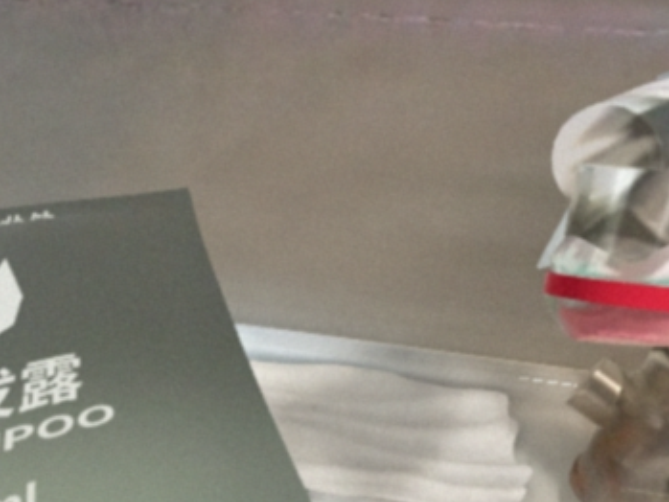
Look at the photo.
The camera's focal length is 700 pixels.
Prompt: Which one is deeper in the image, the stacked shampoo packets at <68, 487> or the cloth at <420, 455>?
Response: the cloth

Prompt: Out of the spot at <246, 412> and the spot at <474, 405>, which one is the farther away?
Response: the spot at <474, 405>

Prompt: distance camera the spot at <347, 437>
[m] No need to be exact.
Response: 0.40 m

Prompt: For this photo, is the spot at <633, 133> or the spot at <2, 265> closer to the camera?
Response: the spot at <2, 265>

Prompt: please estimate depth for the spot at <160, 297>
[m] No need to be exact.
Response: 0.09 m

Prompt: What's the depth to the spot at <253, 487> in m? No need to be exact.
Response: 0.06 m

